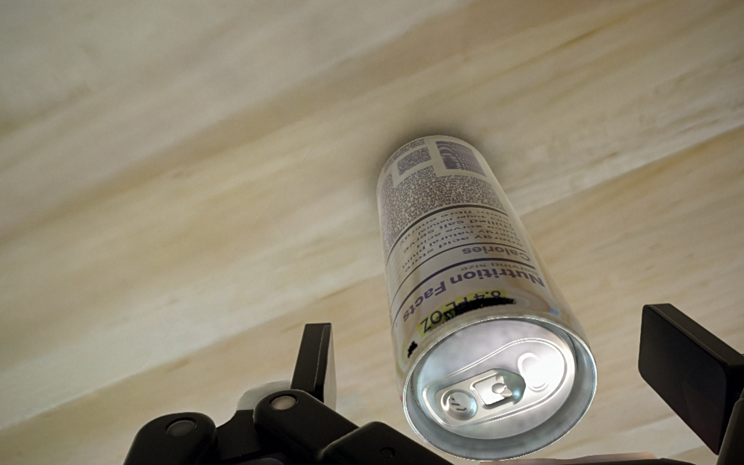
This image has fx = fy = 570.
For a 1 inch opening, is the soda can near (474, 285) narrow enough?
No.
